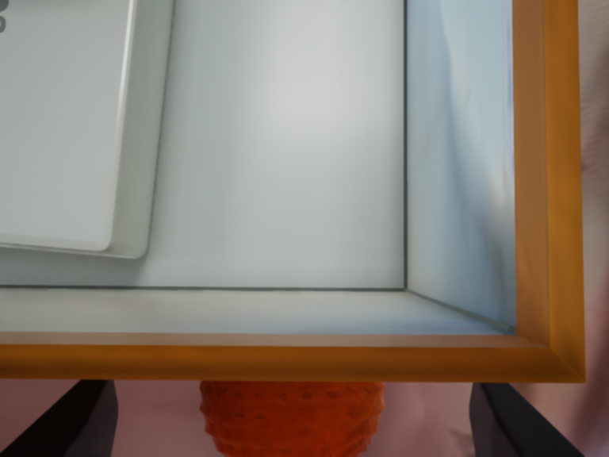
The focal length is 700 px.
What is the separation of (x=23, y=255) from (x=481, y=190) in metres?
0.13

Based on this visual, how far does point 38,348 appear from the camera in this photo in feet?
0.20

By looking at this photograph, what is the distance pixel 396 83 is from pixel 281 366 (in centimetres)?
12.9

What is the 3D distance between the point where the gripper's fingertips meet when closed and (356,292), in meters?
0.05

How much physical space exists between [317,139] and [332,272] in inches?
1.33

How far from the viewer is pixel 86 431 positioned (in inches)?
4.37

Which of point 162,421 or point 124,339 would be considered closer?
point 124,339

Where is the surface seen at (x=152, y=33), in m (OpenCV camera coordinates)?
(-0.035, -0.045, 0.160)

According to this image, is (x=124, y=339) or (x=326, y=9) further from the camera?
(x=326, y=9)

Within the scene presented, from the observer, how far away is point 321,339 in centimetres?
6.6

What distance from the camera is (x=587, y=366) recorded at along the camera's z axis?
0.574 feet

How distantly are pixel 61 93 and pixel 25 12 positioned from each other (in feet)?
0.06

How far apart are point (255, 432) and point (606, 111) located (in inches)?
4.66

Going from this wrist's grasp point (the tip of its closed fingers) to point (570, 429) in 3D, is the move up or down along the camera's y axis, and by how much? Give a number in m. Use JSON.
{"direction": "down", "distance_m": 0.020}

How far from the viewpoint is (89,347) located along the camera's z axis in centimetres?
6.1

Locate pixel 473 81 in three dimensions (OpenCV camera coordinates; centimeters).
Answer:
(2.3, -2.0, 9.3)

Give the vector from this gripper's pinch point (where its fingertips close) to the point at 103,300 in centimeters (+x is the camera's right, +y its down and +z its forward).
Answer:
(-3.5, -1.7, 0.1)

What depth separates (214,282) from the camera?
174 millimetres

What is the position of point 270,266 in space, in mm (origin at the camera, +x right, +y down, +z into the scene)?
(-8, 9, 174)

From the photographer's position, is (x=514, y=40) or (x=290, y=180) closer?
(x=514, y=40)

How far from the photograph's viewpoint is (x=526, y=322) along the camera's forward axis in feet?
0.22

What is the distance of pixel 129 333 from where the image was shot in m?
0.07

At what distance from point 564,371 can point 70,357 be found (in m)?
0.04

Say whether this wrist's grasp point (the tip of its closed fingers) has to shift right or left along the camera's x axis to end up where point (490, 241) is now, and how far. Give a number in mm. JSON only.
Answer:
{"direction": "right", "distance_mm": 24}

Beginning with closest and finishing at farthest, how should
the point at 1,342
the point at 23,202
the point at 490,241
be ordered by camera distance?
the point at 1,342 → the point at 490,241 → the point at 23,202

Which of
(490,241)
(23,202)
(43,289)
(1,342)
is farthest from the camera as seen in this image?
(43,289)

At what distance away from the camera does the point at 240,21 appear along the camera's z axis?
0.587 feet
